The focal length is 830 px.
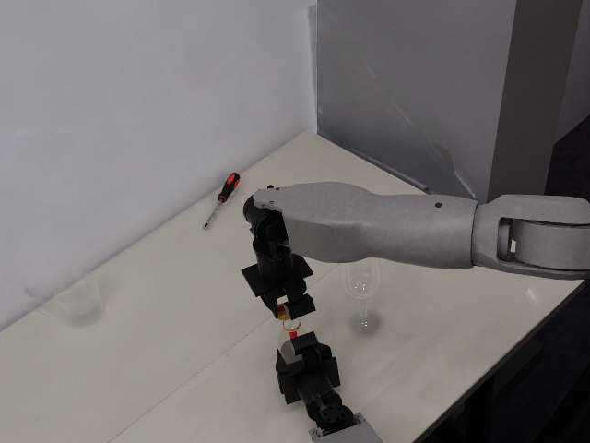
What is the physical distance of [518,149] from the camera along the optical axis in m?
1.846

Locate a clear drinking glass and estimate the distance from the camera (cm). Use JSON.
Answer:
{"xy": [74, 302], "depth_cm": 169.6}

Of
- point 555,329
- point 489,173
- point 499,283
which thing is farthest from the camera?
point 555,329

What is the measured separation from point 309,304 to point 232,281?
0.479 meters

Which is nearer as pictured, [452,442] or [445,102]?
[445,102]

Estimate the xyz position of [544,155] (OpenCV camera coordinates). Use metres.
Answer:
(0.588, -0.155, 1.958)

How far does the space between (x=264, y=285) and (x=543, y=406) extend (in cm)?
129.1

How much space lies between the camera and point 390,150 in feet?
6.589

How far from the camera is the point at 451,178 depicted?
1.897 m

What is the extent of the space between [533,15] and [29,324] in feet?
3.911

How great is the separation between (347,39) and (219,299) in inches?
27.27

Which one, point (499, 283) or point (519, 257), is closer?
point (519, 257)

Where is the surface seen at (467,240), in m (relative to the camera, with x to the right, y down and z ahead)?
(0.236, 0.026, 1.135)

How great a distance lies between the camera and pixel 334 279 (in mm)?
1717

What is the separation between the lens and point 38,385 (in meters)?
1.589

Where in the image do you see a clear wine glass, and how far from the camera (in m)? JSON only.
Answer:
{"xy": [364, 281], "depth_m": 1.498}

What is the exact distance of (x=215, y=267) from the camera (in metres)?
1.780

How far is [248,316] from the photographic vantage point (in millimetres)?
1666

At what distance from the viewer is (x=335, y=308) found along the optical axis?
165.7 centimetres
